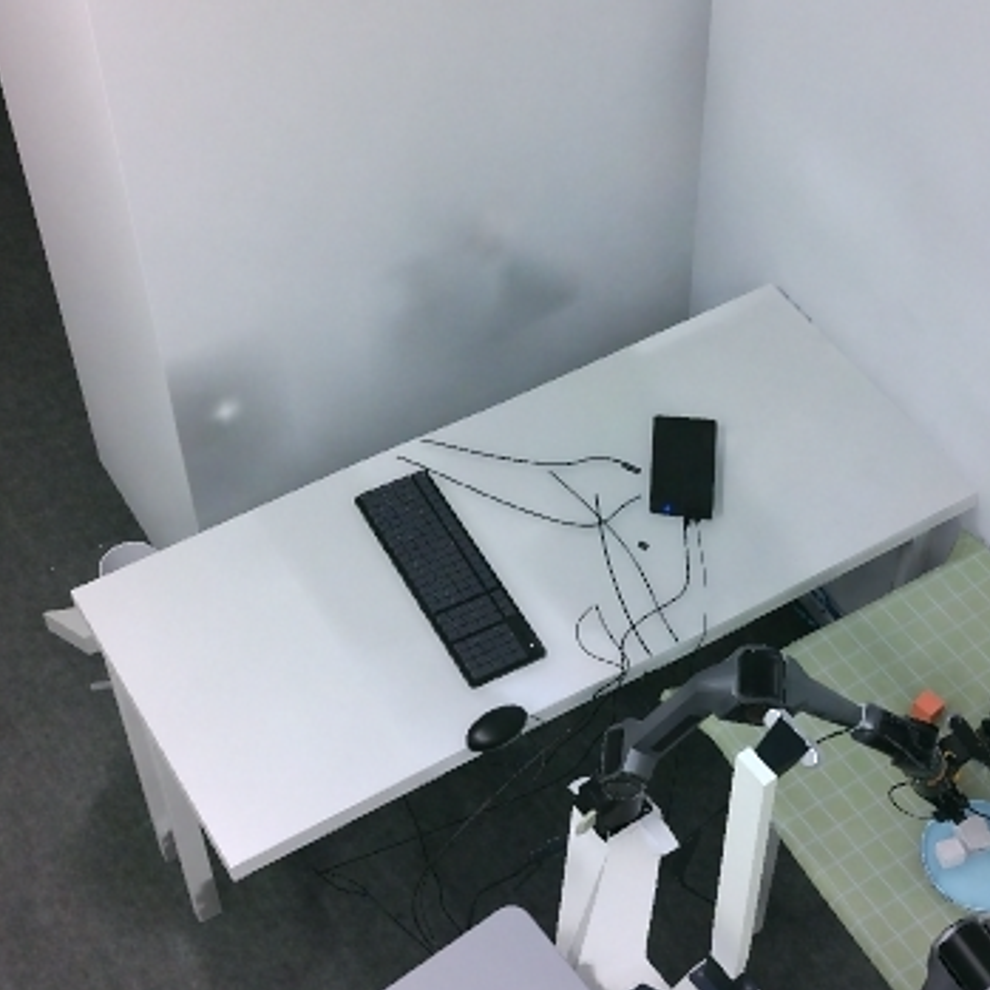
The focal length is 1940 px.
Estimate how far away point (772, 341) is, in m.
3.520
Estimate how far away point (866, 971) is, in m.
3.558
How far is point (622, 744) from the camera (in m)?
2.771
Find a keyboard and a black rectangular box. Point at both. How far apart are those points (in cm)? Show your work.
Keyboard: pixel (392, 514), depth ≈ 324.2 cm
Black rectangular box: pixel (682, 446), depth ≈ 331.7 cm
Offset across the image ≈ 50.4 cm
Depth offset = 331.7 − 324.2 = 7.5 cm
Straight-line distance = √(offset across the image² + depth offset²) = √(50.4² + 7.5²) = 51.0 cm
